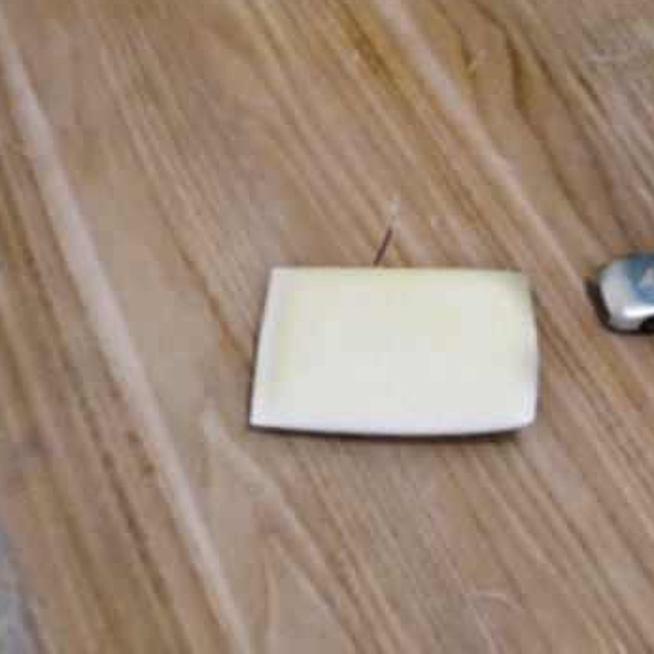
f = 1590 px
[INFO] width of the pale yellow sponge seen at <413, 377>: 10.5cm
